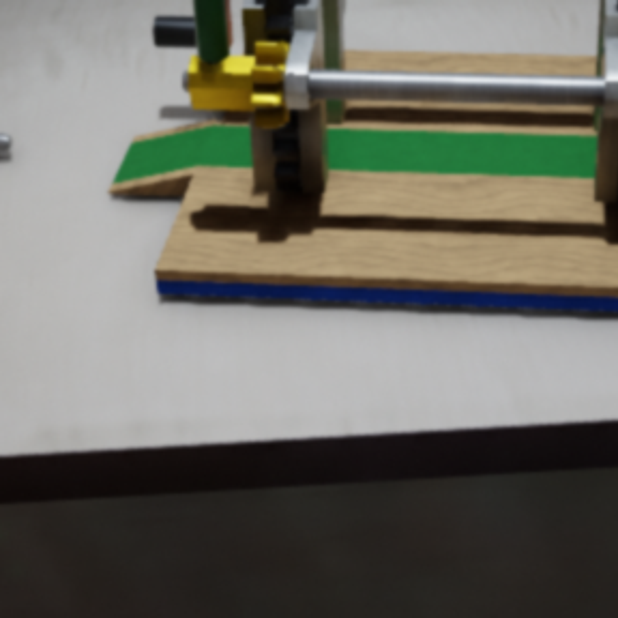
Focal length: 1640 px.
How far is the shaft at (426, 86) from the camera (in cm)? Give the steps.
Actual size ~ 9.9 cm
Edges: (309, 84), (604, 91)
Size in the image = sqrt((604 - 309)**2 + (91 - 84)**2) = 295 px
Distance from the camera = focal length * actual size / size in the image = 1640 * 9.9 / 295 = 55.0 cm
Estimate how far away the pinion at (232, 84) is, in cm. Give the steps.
Actual size ~ 3.2 cm
Edges: (188, 84), (282, 84)
Size in the image = 282 - 188 = 94 px
Distance from the camera = focal length * actual size / size in the image = 1640 * 3.2 / 94 = 55.8 cm
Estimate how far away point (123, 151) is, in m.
0.66
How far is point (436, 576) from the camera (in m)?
0.54
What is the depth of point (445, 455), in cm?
50.4
